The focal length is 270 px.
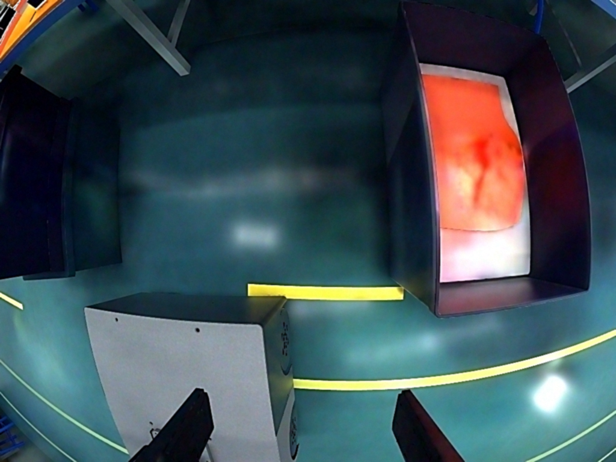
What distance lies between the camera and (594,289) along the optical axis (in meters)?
0.672

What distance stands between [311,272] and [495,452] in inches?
48.20

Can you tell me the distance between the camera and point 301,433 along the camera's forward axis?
30.97 inches

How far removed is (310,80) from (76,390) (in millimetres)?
1935

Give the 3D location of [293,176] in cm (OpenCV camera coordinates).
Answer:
(-4.4, -16.8, 81.3)

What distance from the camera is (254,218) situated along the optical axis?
0.822 meters

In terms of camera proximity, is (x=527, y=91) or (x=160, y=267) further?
(x=160, y=267)

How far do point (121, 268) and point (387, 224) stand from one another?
99.8 cm

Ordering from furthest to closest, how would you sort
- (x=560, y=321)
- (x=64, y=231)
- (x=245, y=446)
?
(x=560, y=321) > (x=64, y=231) > (x=245, y=446)

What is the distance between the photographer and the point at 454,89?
22.74 inches

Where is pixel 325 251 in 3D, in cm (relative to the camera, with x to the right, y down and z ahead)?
(5.1, 6.2, 79.8)

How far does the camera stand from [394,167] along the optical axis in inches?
26.64

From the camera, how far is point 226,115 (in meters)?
0.843

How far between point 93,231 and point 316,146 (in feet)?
2.719

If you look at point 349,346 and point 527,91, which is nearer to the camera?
point 527,91

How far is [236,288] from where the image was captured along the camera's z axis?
0.822m

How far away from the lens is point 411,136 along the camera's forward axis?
1.622ft
